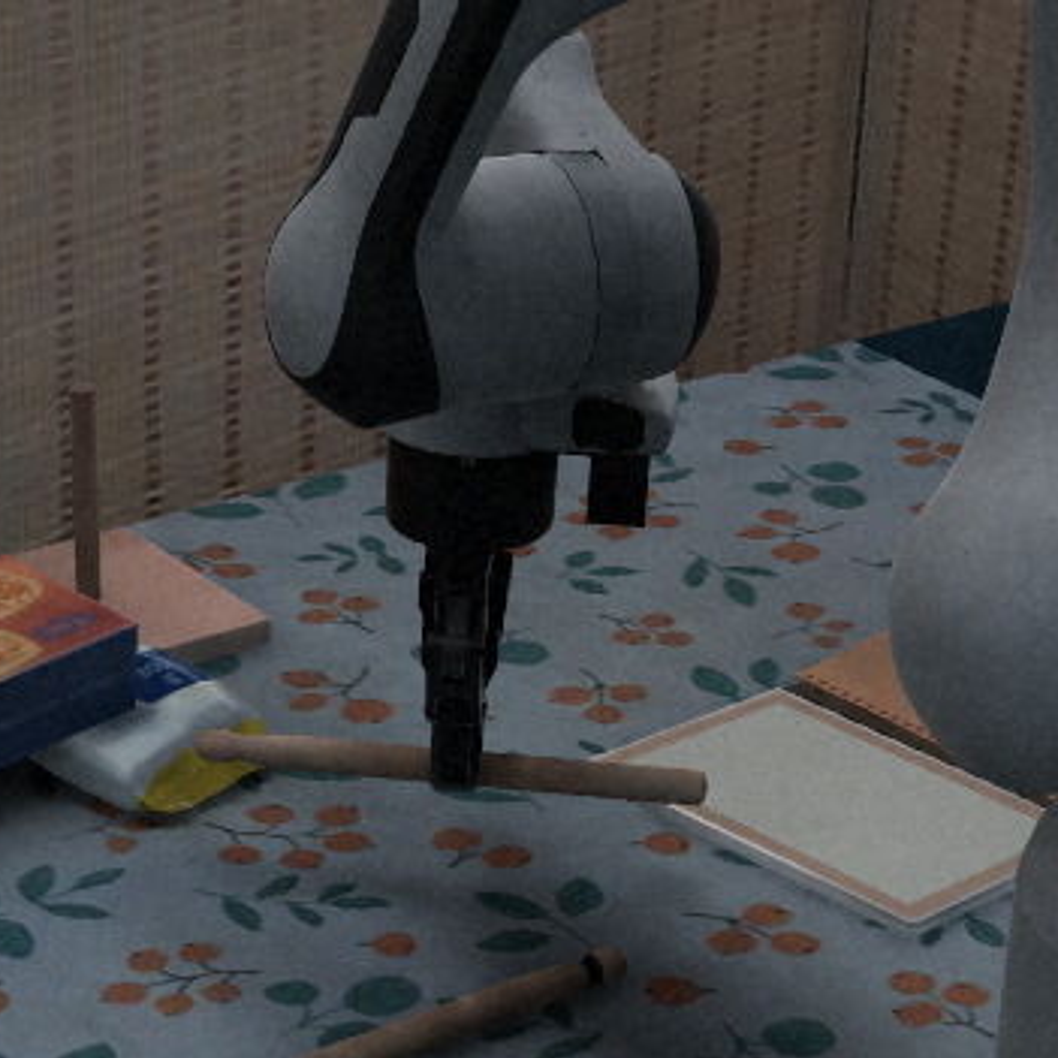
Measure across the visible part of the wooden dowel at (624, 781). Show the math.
Real span ≈ 10.4 cm
Edges: (479, 769), (707, 788)
Span in the image = √((707 - 479)² + (788 - 769)²) = 229 px
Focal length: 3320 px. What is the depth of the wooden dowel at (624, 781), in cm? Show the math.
Depth = focal length × real span / span in the image = 3320 × 10.4 / 229 = 150.8 cm
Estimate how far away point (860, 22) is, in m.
2.521
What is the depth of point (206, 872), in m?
1.556
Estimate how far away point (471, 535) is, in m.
1.432
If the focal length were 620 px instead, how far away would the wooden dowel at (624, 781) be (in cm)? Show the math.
Depth = focal length × real span / span in the image = 620 × 10.4 / 229 = 28.2 cm
